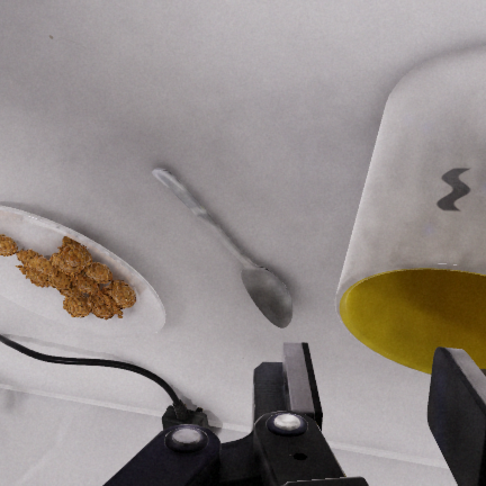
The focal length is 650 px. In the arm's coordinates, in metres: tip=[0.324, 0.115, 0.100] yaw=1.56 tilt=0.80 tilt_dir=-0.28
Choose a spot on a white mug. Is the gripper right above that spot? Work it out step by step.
White mug: at (473, 208)
Spot straight below the gripper: (444, 25)
Gap right in the image ~ 0.020 m
Gap up in the image ~ -0.004 m
Image right, in the arm's axes = (cos(yaw), sin(yaw)) = (cos(1.56), sin(1.56)) = (0.011, 1.000)
Image up, in the arm's axes = (-sin(yaw), cos(yaw)) = (-1.000, 0.011)
Move = gap right * image right + gap up * image up = 0.020 * (0.011, 1.000) + (-0.004) * (-1.000, 0.011) = (0.004, 0.020) m
Goal = tip + move = (0.324, 0.115) + (0.004, 0.020) = (0.328, 0.135) m
Distance to move = sqrt(0.004**2 + 0.020**2) = 0.02040 m
Lined up (within 0.02 m)? 0.02040 >= 0.02, so no
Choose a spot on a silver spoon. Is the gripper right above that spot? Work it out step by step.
Silver spoon: at (279, 307)
Spot straight below the gripper: (444, 25)
Gap right in the image ~ -0.043 m
Gap up in the image ~ -0.237 m
Image right, in the arm's axes = (cos(yaw), sin(yaw)) = (cos(1.56), sin(1.56)) = (0.011, 1.000)
Image up, in the arm's axes = (-sin(yaw), cos(yaw)) = (-1.000, 0.011)
Move = gap right * image right + gap up * image up = -0.043 * (0.011, 1.000) + (-0.237) * (-1.000, 0.011) = (0.237, -0.046) m
Goal = tip + move = (0.324, 0.115) + (0.237, -0.046) = (0.561, 0.069) m
Distance to move = sqrt(0.237**2 + (-0.046)**2) = 0.241 m
Lined up (within 0.02 m)? 0.241 >= 0.02, so no
